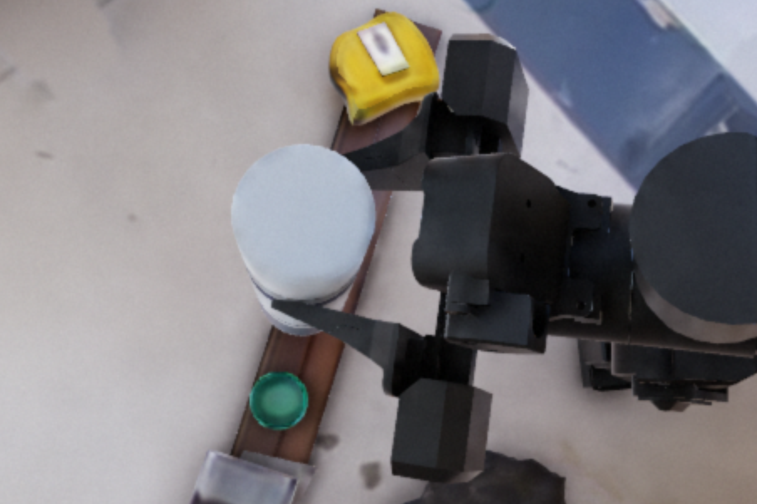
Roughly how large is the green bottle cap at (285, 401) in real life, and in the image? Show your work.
Physical size ≈ 3.8 cm
Opposite edges: (249, 401), (307, 401)
Apparent size = 307 − 249 = 58 px
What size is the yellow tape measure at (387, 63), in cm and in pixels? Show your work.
Physical size ≈ 7.2 cm
Opposite edges: (335, 89), (428, 44)
Apparent size = √((428 − 335)² + (89 − 44)²) = 103 px
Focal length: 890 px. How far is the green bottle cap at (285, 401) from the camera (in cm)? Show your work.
Depth = focal length × physical size / apparent size = 890 × 3.8 / 58 = 58.3 cm
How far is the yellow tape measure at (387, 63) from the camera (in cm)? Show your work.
Depth = focal length × physical size / apparent size = 890 × 7.2 / 103 = 62.2 cm
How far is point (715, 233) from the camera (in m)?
0.26
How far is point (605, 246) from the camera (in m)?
0.34
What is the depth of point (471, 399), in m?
0.35
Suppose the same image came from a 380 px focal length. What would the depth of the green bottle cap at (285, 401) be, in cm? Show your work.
Depth = focal length × physical size / apparent size = 380 × 3.8 / 58 = 24.9 cm
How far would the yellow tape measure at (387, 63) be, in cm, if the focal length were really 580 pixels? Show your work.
Depth = focal length × physical size / apparent size = 580 × 7.2 / 103 = 40.5 cm
